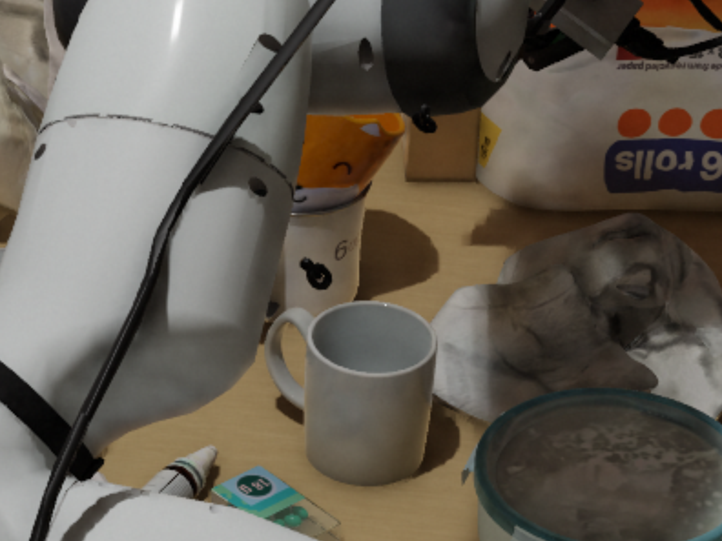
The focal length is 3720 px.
The surface at (101, 418) has a depth from the camera of 5.0 feet.
The surface at (181, 97) has a depth from the camera of 5.0 feet.
The small white mug at (391, 377) has a depth from the camera of 7.1 feet.
The surface at (666, 172) has a depth from the camera of 8.1 feet.
The surface at (648, 250) has a depth from the camera of 7.4 feet.
The surface at (340, 467) has a depth from the camera of 7.2 feet.
The straight-line distance between the surface at (666, 172) and the surface at (340, 467) is 1.3 feet.
The camera sees the surface at (591, 405) at a depth of 7.1 feet.
